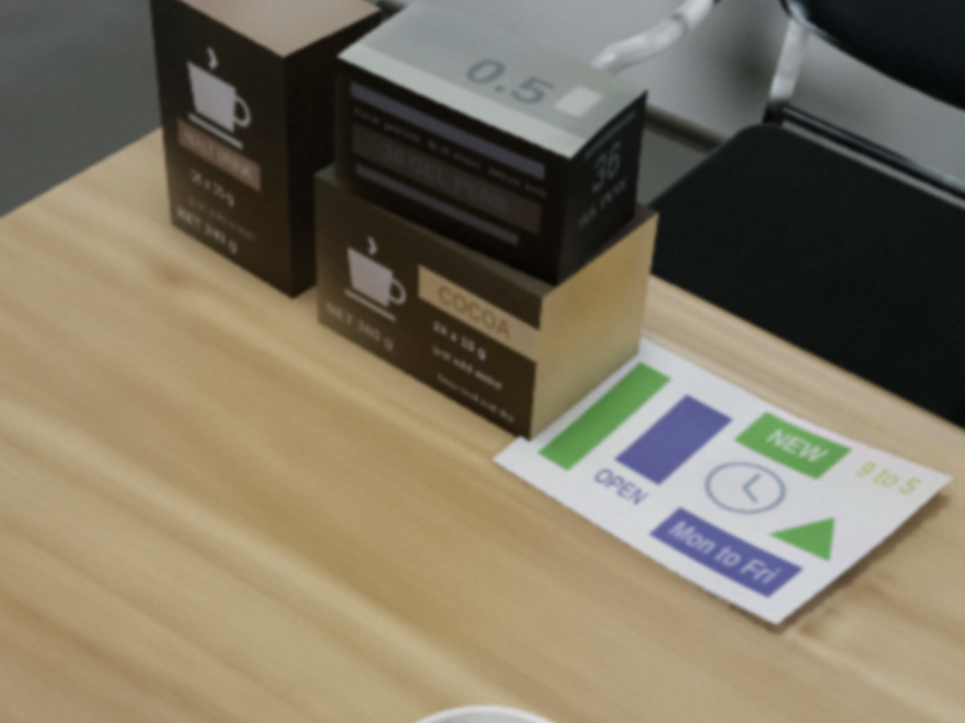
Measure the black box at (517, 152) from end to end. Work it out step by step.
True size ≈ 16.0 cm
Edges: (334, 76), (636, 202)
Apparent size = √((636 − 334)² + (202 − 76)²) = 327 px
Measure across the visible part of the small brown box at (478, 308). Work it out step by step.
True size ≈ 17.6 cm
Edges: (317, 288), (641, 330)
Apparent size = √((641 − 317)² + (330 − 288)²) = 327 px
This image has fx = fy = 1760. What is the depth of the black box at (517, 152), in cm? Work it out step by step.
Depth = focal length × true size ÷ apparent size = 1760 × 16.0 ÷ 327 = 86.1 cm
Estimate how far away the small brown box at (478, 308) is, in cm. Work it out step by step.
Depth = focal length × true size ÷ apparent size = 1760 × 17.6 ÷ 327 = 94.7 cm
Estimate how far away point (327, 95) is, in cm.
92.2
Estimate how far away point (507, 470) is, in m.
0.909
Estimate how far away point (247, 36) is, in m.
0.889
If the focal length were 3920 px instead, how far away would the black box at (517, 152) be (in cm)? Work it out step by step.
Depth = focal length × true size ÷ apparent size = 3920 × 16.0 ÷ 327 = 191.8 cm
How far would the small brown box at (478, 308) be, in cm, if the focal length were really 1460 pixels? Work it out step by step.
Depth = focal length × true size ÷ apparent size = 1460 × 17.6 ÷ 327 = 78.6 cm
